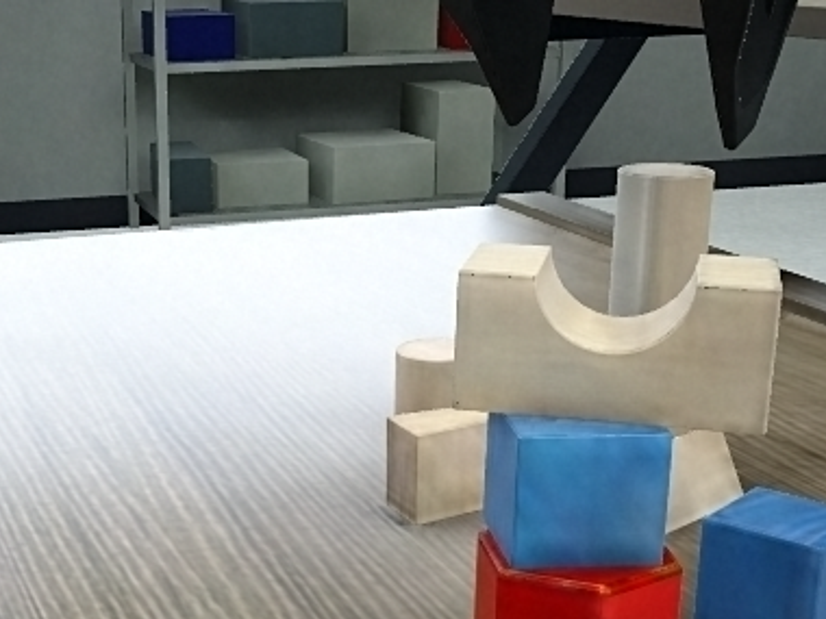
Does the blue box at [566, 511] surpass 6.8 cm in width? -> No
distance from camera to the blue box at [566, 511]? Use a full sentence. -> The blue box at [566, 511] appears at a camera distance of 30.1 cm.
